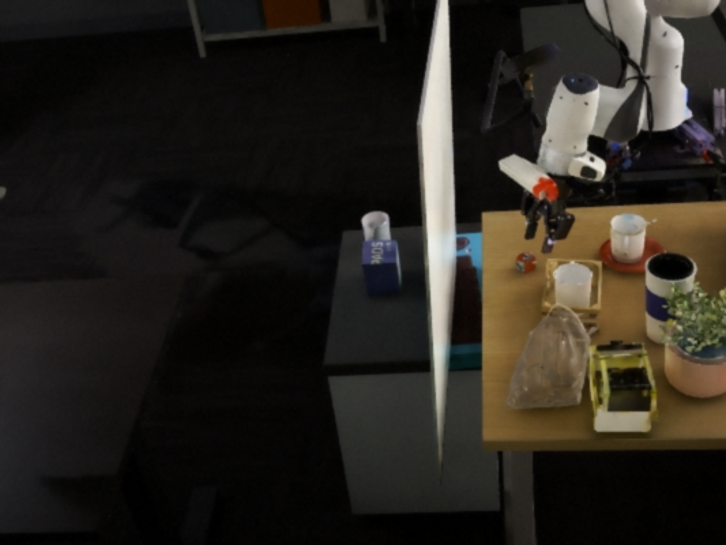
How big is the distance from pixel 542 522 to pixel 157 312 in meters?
1.122

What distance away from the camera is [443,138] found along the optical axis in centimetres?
181.2

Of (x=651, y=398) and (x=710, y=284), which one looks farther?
(x=710, y=284)

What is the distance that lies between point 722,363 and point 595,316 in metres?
0.268

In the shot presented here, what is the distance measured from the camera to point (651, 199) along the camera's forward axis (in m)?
2.457

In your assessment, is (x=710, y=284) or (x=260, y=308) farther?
(x=260, y=308)

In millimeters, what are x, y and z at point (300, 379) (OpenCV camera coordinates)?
(-198, 338, 2966)

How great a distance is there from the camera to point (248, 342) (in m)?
3.143

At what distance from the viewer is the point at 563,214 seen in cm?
183.0

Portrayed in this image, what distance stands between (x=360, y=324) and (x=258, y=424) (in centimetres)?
72.3

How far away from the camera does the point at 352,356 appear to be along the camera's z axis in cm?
217.5

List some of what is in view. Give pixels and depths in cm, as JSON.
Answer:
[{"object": "green potted plant", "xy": [692, 337], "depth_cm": 166.3}, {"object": "plastic bag", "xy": [557, 378], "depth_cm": 161.7}, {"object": "yellow box", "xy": [620, 384], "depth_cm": 155.8}]

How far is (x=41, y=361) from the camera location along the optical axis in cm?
202.0

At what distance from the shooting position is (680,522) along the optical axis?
2.370 metres

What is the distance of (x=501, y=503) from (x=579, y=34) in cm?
155.3

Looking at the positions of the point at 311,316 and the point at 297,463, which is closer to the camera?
the point at 297,463

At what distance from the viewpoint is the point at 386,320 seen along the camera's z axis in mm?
2265

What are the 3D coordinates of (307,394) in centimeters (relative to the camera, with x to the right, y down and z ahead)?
(-17.3, 37.8, 290.7)
